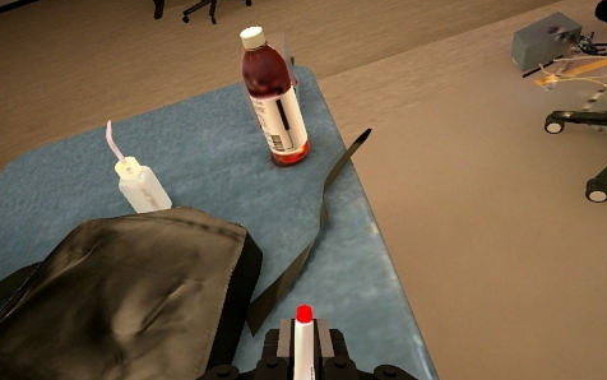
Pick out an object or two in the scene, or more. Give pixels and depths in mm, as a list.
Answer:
- white squeeze bottle (138, 195): 574 mm
- red drink bottle (269, 107): 565 mm

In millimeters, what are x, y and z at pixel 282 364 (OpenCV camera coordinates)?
(-8, 68, 155)

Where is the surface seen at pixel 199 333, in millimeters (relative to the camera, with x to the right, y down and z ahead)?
(-105, 145, 402)

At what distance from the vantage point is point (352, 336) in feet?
1.384

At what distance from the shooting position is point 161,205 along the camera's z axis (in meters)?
0.601

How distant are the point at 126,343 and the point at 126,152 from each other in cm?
48.0

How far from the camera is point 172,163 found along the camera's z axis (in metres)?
0.719

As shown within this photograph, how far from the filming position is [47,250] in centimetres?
62.8

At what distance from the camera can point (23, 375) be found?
1.273 ft

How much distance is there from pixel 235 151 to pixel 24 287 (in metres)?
0.365

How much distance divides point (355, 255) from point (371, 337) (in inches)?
4.12

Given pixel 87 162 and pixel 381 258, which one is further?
pixel 87 162

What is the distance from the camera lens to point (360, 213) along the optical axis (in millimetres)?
537

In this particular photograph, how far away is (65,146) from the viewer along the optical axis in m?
0.860

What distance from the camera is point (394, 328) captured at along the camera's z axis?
0.418 meters

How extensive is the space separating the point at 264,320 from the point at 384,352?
0.136 metres

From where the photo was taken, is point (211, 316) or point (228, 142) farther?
point (228, 142)

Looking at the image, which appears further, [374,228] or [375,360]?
[374,228]
